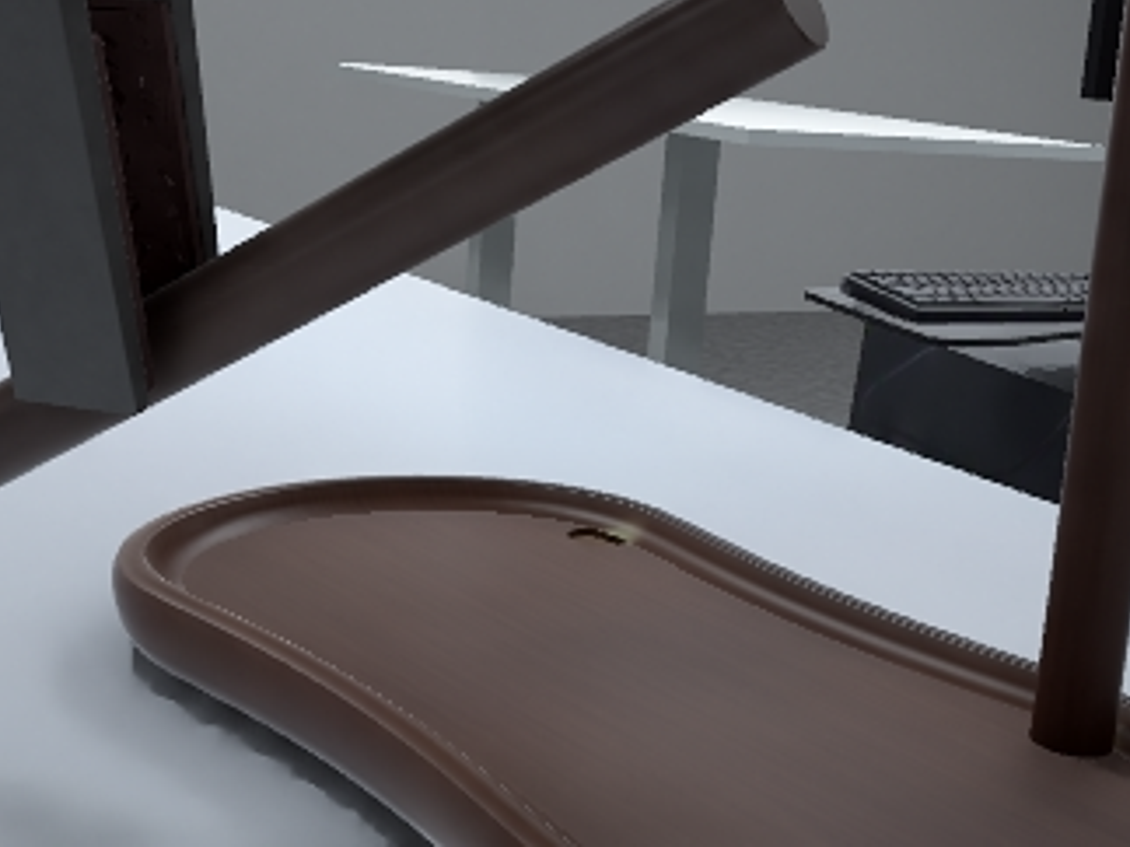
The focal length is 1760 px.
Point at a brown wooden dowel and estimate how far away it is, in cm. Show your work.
Position in the image: (467, 155)
Endpoints: (441, 126), (495, 223)
Apparent size = √((495 - 441)² + (223 - 126)²) = 111 px
Physical size ≈ 1.5 cm
Depth = focal length · physical size / apparent size = 1760 · 1.5 / 111 = 23.8 cm
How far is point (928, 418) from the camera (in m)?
2.169
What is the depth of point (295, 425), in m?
0.559
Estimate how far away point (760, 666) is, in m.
0.342
